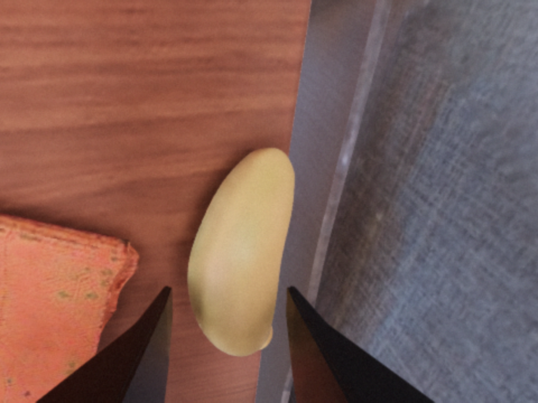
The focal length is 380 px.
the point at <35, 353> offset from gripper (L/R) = Left by 8 centimetres
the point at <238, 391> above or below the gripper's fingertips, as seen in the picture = Below
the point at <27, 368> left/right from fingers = Left by 8 centimetres
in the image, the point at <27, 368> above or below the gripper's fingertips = Below
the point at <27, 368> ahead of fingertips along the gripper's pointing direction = 1 centimetre
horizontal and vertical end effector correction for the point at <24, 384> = Left by 9 centimetres, down by 4 centimetres
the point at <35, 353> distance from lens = 15 centimetres
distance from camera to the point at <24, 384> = 16 centimetres
